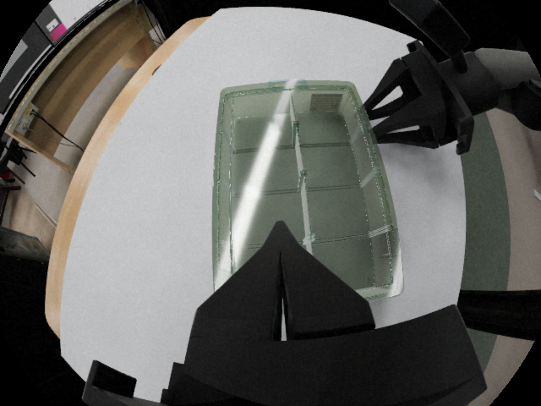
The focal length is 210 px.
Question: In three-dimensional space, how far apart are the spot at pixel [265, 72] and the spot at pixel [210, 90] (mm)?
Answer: 79 millimeters.

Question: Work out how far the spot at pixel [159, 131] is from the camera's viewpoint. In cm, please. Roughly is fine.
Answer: 23 centimeters.

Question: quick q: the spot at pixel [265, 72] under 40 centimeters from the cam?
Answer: Yes.

